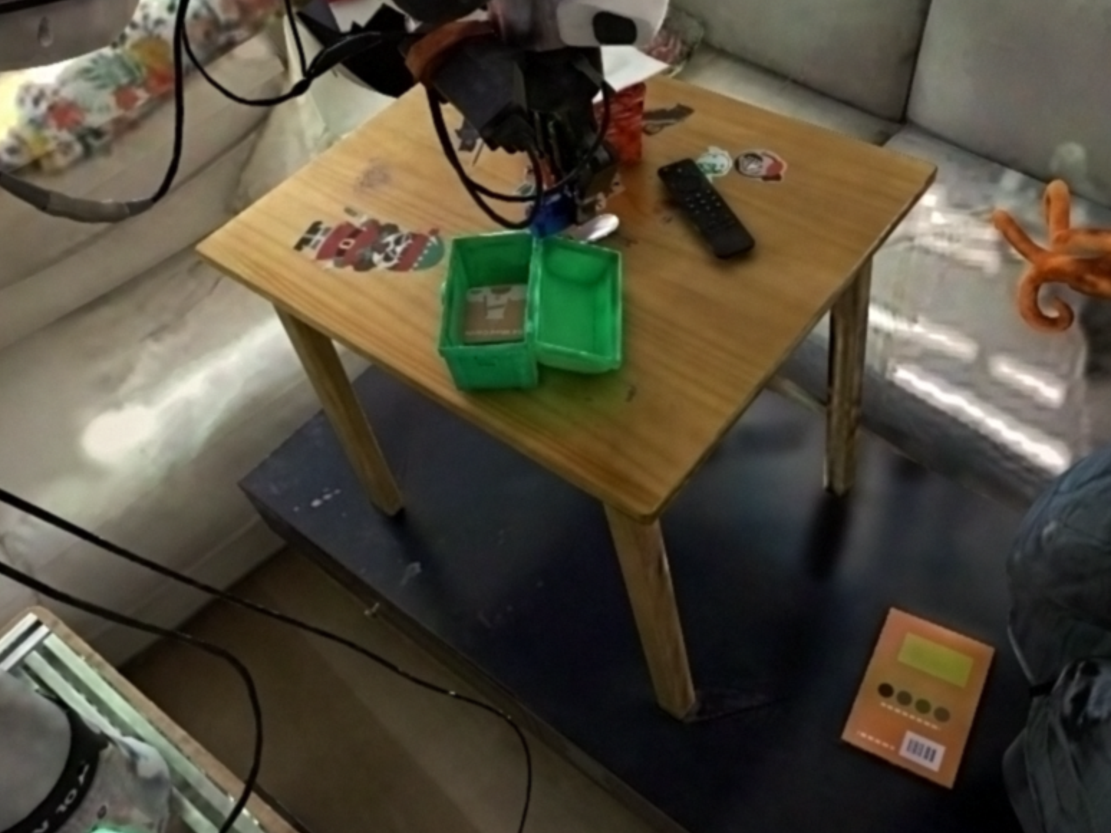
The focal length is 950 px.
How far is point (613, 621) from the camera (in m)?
1.274
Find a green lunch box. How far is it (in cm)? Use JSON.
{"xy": [583, 286], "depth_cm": 90.5}
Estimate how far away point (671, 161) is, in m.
1.018
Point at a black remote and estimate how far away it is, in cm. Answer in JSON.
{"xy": [688, 191], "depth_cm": 96.3}
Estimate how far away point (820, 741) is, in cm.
114.6
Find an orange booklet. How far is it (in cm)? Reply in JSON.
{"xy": [894, 700], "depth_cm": 116.1}
